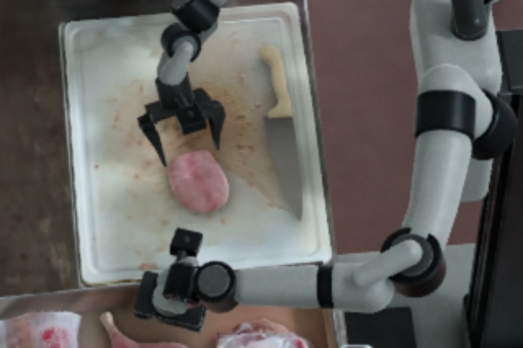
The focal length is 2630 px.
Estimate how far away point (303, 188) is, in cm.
433.2
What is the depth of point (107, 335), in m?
4.213
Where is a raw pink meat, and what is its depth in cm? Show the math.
Location: (192, 169)
Edge pixels: (168, 173), (213, 159)
Apparent size = √((213 - 168)² + (173 - 159)²) = 47 px
True size ≈ 7.8 cm
Depth = focal length × true size / apparent size = 2630 × 7.8 / 47 = 436.5 cm
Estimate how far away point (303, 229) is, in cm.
429.2
